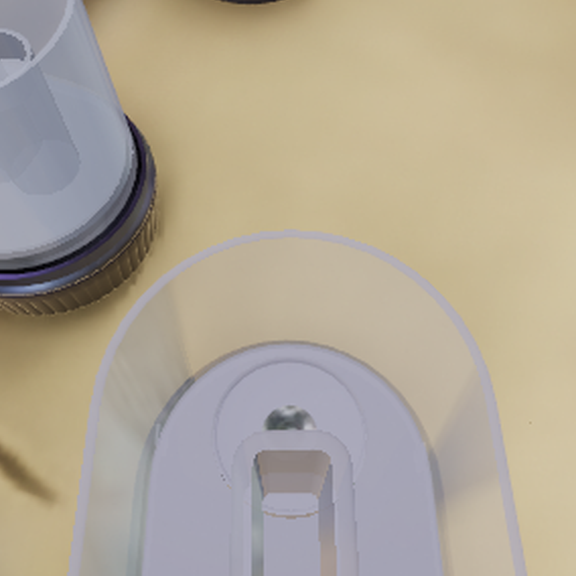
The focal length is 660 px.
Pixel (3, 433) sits 20 centimetres from the camera.
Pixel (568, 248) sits 23 centimetres from the camera.
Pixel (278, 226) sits 23 centimetres from the camera.
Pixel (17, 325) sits 22 centimetres from the camera.
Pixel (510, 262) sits 23 centimetres from the camera.
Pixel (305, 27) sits 27 centimetres from the camera.
